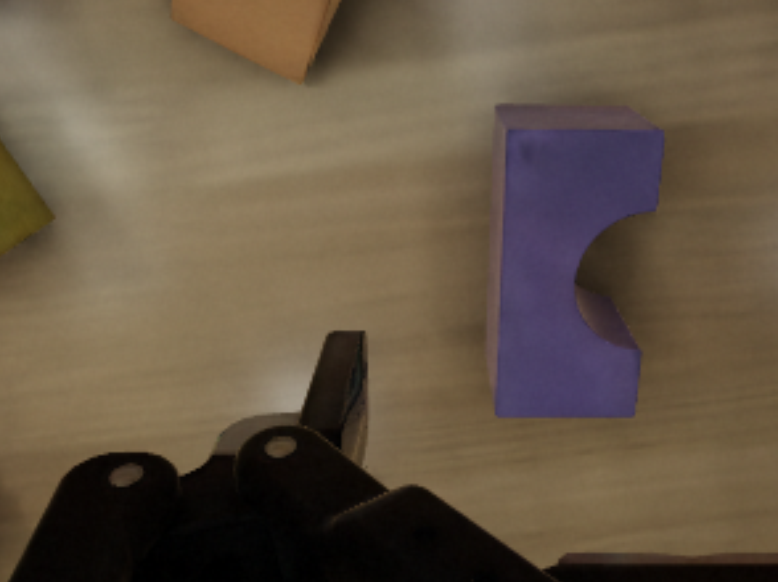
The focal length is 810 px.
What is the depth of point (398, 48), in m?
0.216
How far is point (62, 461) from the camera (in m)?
0.258
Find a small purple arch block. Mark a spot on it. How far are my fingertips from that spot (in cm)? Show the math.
Where the fingertips would meet: at (579, 350), depth ≈ 16.6 cm
Small purple arch block: at (535, 183), depth ≈ 19.1 cm
Forward = object depth - fingertip depth = 19.1 - 16.6 = 2.5 cm
Right of the fingertips ≈ -0.6 cm
Down from the fingertips ≈ -3.7 cm
Distance = √(forward² + right² + down²) = √(2.5² + (-0.6)² + (-3.7)²) = 4.5 cm
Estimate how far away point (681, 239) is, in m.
0.237
